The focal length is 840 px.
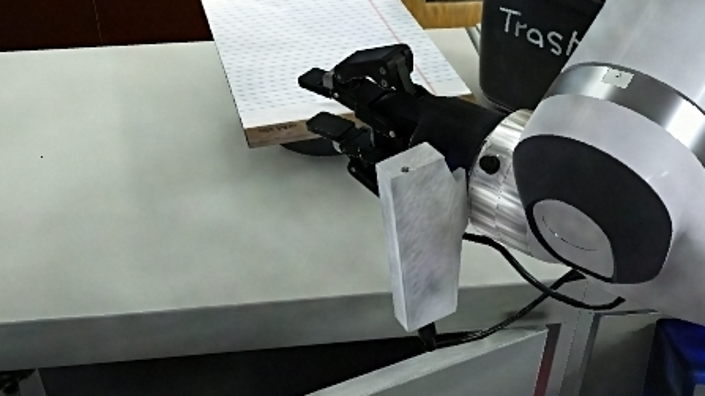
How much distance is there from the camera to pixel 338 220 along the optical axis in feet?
2.56

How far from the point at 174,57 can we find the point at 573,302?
0.60 meters

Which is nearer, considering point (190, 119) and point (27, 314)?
point (27, 314)

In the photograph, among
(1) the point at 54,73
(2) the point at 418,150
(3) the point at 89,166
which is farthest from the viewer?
(1) the point at 54,73

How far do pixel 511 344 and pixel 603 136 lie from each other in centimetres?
39.7

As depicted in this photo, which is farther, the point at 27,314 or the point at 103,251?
the point at 103,251

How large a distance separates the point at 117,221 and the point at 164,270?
0.09 meters

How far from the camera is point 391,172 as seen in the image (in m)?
0.48

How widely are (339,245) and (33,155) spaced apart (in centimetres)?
34.4

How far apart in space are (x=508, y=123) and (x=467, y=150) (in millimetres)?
31

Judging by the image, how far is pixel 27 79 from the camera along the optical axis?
97.1 centimetres

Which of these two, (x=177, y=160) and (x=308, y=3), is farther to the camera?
(x=308, y=3)

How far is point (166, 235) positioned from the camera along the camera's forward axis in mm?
761

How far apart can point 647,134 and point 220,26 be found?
0.58 meters

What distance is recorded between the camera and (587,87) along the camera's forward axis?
0.41 metres

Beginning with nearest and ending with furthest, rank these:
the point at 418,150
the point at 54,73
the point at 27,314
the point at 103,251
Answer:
the point at 418,150
the point at 27,314
the point at 103,251
the point at 54,73

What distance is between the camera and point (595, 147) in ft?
1.29

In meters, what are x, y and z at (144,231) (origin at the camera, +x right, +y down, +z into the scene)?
(-0.191, 0.030, 0.766)

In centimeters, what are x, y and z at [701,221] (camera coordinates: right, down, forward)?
(17.0, 1.1, 41.1)

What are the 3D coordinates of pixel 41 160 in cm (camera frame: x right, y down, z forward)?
(-31.8, -3.9, 84.9)

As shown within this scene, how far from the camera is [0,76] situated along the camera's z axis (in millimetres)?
975

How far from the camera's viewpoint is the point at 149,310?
0.69 m

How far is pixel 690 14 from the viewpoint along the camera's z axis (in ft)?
1.34
